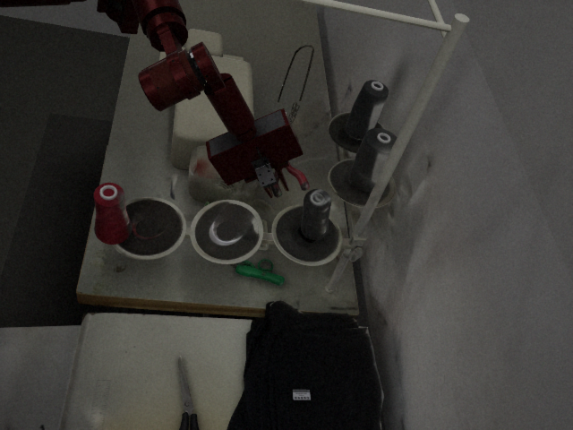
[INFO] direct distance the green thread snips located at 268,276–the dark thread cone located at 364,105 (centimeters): 37
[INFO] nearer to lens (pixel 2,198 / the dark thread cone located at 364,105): dark thread cone located at 364,105
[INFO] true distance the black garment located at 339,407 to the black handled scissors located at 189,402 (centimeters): 24
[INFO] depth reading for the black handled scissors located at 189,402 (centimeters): 80
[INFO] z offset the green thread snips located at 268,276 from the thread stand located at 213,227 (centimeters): 14
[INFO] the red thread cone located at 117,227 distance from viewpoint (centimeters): 74
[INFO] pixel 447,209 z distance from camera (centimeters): 81
